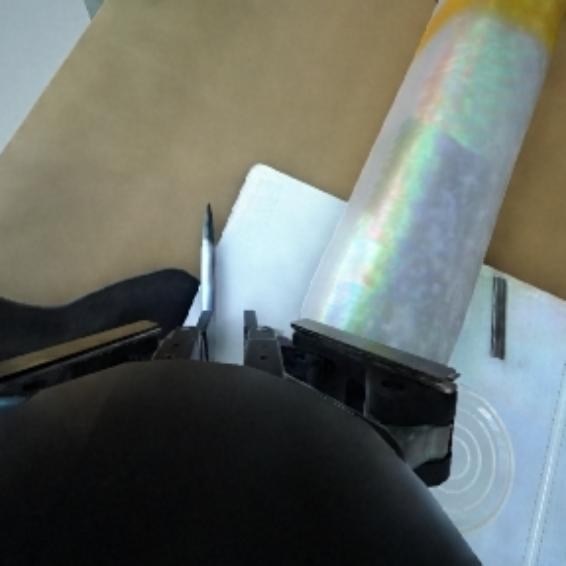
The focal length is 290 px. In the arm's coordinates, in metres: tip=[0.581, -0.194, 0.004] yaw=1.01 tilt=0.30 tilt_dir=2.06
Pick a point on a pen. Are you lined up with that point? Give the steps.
Pen: at (205, 282)
Spot straight below the gripper: (226, 326)
Error right in the picture ~ -0.015 m
Error up in the picture ~ 0.027 m
Picture right, in the arm's axes = (cos(yaw), sin(yaw)) = (cos(1.01), sin(1.01)) = (0.532, 0.847)
Picture up, in the arm's axes = (-sin(yaw), cos(yaw)) = (-0.847, 0.532)
Move = error right * picture right + error up * picture up = -0.015 * (0.532, 0.847) + 0.027 * (-0.847, 0.532) = (-0.031, 0.002) m
Target = tip + move = (0.581, -0.194) + (-0.031, 0.002) = (0.550, -0.192) m
Length of the move = sqrt((-0.031)**2 + 0.002**2) = 0.031 m
Lined up (within 0.02 m)? 0.031 >= 0.02, so no
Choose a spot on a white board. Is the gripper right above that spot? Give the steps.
White board: at (523, 386)
Spot straight below the gripper: (226, 326)
Error right in the picture ~ 0.211 m
Error up in the picture ~ -0.042 m
Picture right, in the arm's axes = (cos(yaw), sin(yaw)) = (cos(1.01), sin(1.01)) = (0.532, 0.847)
Picture up, in the arm's axes = (-sin(yaw), cos(yaw)) = (-0.847, 0.532)
Move = error right * picture right + error up * picture up = 0.211 * (0.532, 0.847) + (-0.042) * (-0.847, 0.532) = (0.148, 0.156) m
Target = tip + move = (0.581, -0.194) + (0.148, 0.156) = (0.729, -0.038) m
Length of the move = sqrt(0.148**2 + 0.156**2) = 0.215 m
Lined up (within 0.02 m)? 0.215 >= 0.02, so no
